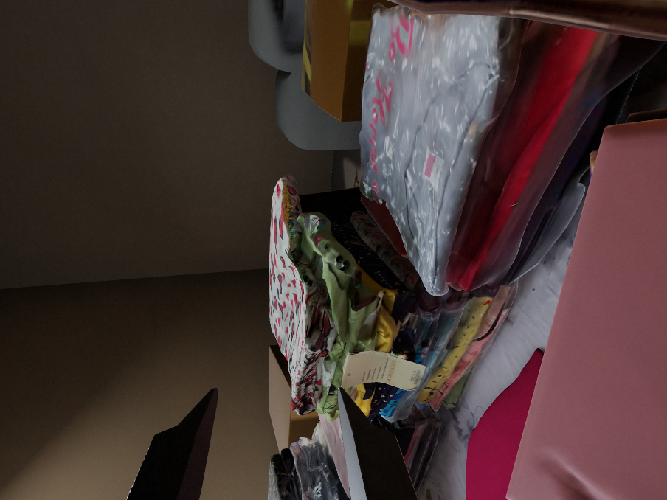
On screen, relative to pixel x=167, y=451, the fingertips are higher.
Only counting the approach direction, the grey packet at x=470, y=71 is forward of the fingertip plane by 21.4 cm.
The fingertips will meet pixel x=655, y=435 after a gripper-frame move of 16.0 cm to the right, 2.9 cm down and 1.0 cm forward.
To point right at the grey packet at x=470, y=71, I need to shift 13.9 cm to the right and 13.1 cm up.
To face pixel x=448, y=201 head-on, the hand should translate 14.1 cm to the right and 3.4 cm up.
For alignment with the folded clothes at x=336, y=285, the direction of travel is right.
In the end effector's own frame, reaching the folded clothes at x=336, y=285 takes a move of 6.0 cm to the right, 7.6 cm down and 31.1 cm forward.
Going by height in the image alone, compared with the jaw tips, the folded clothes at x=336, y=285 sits higher.
